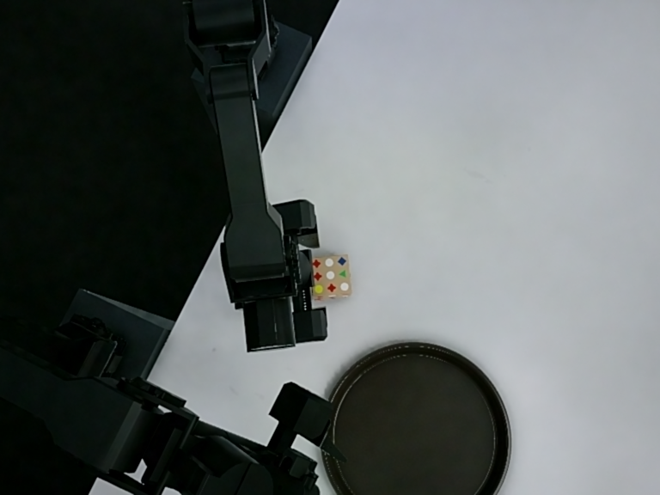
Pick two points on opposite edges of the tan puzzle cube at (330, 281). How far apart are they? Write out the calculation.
True size ≈ 6.3 cm
Edge pixels: (328, 256), (332, 298)
Size in the image = √((332 - 328)² + (298 - 256)²) = 42 px
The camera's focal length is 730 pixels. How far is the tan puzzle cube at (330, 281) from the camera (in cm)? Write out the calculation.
Distance from the camera = focal length · true size / size in the image = 730 · 6.3 / 42 = 109.5 cm
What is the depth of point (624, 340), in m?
1.072
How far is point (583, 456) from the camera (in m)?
1.043
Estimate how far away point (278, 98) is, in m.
1.112
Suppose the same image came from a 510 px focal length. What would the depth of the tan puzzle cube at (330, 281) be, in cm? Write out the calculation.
Distance from the camera = focal length · true size / size in the image = 510 · 6.3 / 42 = 76.5 cm
